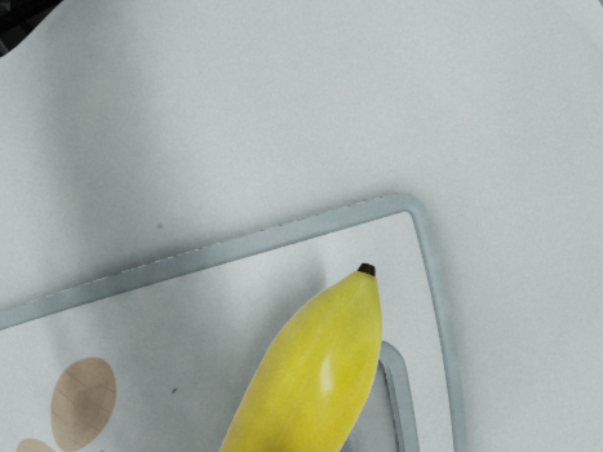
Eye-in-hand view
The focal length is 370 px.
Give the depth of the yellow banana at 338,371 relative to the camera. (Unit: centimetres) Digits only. 8.8
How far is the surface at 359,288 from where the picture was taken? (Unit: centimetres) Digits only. 9.9
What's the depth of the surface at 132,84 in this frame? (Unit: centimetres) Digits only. 16.1
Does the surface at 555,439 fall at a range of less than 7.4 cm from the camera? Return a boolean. False
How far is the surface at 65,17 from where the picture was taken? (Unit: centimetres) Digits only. 15.8
